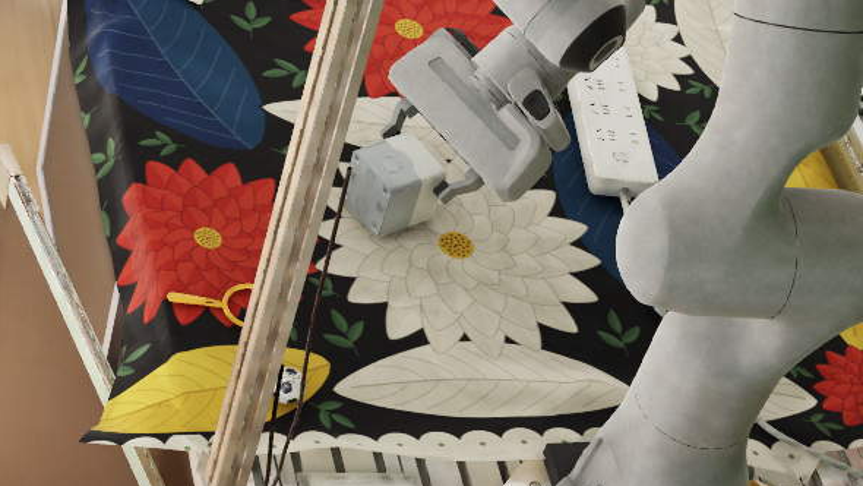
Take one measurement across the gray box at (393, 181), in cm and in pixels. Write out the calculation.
Physical size ≈ 9.3 cm
Endpoints: (379, 142), (410, 225)
Size in pixels = √((410 - 379)² + (225 - 142)²) = 89 px
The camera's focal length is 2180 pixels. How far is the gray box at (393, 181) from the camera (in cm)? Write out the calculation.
Distance from the camera = focal length · physical size / size in pixels = 2180 · 9.3 / 89 = 227.8 cm
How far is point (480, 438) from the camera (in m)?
2.063
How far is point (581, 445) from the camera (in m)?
2.048
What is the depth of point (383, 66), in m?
2.449
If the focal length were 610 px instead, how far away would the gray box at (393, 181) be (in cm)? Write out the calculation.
Distance from the camera = focal length · physical size / size in pixels = 610 · 9.3 / 89 = 63.7 cm
